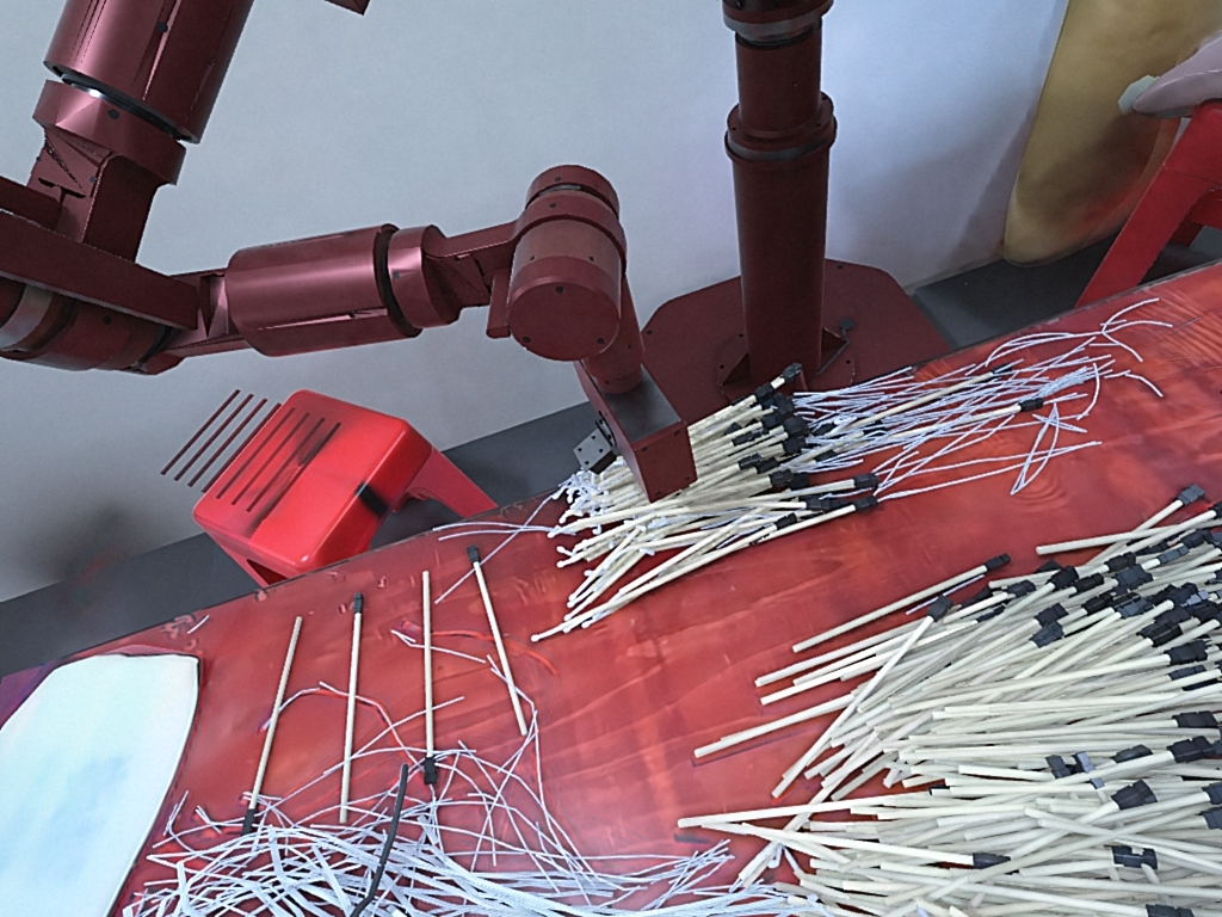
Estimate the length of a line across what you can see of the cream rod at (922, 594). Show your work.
Physical size ~ 19.2 cm
Edges: (796, 651), (1010, 556)
Apparent size = sqrt((1010 - 796)**2 + (651 - 556)**2) = 234 px
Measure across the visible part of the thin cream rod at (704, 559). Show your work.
Physical size ~ 22.1 cm
Edges: (577, 620), (796, 516)
Apparent size = sqrt((796 - 577)**2 + (620 - 516)**2) = 242 px
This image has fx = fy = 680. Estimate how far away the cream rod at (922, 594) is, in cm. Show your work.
Distance = focal length * physical size / apparent size = 680 * 19.2 / 234 = 55.8 cm
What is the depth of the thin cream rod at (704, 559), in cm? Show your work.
Distance = focal length * physical size / apparent size = 680 * 22.1 / 242 = 62.1 cm
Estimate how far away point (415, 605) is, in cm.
67.4
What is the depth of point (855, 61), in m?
1.162
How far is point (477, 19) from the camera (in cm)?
97.8
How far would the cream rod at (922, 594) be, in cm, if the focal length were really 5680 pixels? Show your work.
Distance = focal length * physical size / apparent size = 5680 * 19.2 / 234 = 466.1 cm
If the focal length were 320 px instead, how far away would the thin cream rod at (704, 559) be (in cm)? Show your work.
Distance = focal length * physical size / apparent size = 320 * 22.1 / 242 = 29.2 cm
